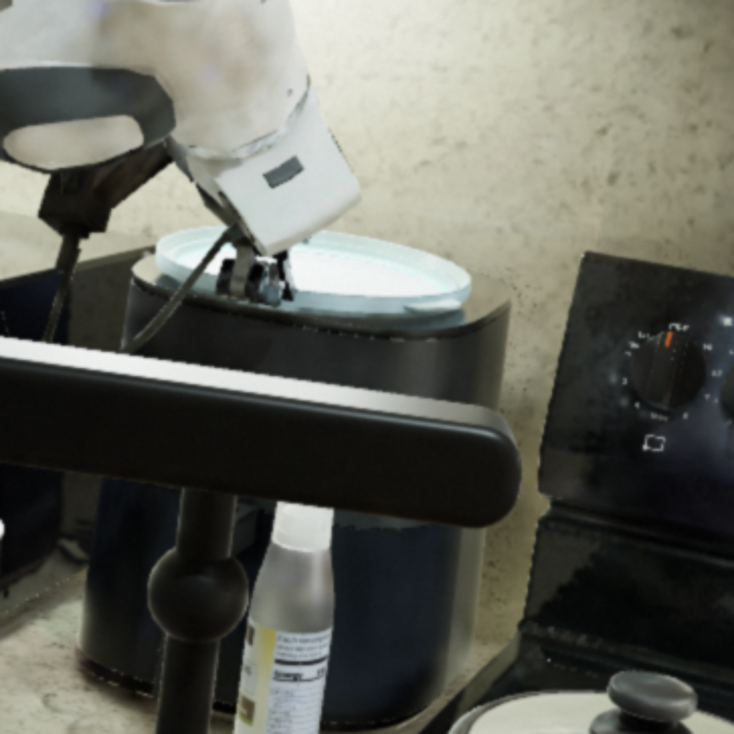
Q1. How far apart, point to point, are point x=605, y=146 and point x=526, y=71? (Unit: m)
A1. 0.08m

Q2. I wonder if point x=116, y=344 is further away from the camera than point x=364, y=672. Write 1 for yes and 0 for no.
A2. 1

Q3. Looking at this photo, is point x=124, y=369 or point x=605, y=146 farther from where the picture was taken?
A3. point x=605, y=146

